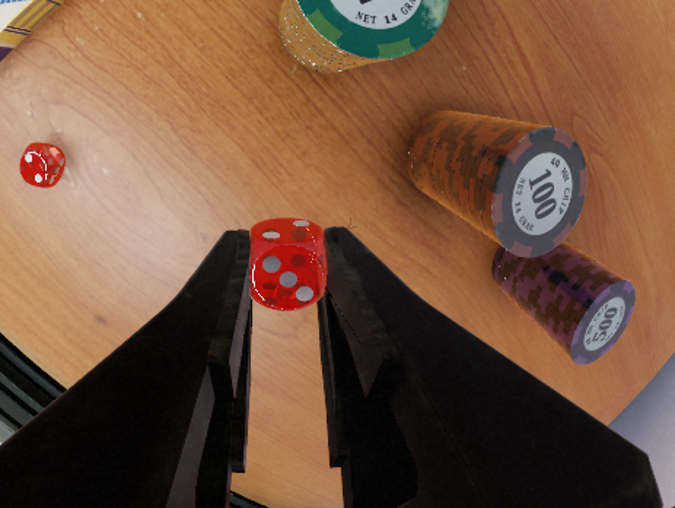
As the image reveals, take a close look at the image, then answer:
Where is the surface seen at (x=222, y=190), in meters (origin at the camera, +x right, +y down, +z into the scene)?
(-0.048, -0.026, 0.155)

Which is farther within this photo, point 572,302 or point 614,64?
point 614,64

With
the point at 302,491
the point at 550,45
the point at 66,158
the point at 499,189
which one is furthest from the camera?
the point at 302,491

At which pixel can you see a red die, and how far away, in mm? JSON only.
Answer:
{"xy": [45, 171], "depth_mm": 122}

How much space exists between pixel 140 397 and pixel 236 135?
13.2 cm

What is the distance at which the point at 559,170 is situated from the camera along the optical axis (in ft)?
0.34

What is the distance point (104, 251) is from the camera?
6.16 inches

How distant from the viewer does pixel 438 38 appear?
0.479 ft

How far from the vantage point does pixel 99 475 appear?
0.02 metres

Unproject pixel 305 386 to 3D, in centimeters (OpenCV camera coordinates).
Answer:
(-1.5, 7.3, 20.7)

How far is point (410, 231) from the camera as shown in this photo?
0.18 meters

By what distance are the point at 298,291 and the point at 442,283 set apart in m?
0.13

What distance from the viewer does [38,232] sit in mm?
146

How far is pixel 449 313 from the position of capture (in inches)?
8.01

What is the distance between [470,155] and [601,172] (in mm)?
138

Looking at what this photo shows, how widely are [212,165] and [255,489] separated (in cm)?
23.0

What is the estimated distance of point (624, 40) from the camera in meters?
0.16
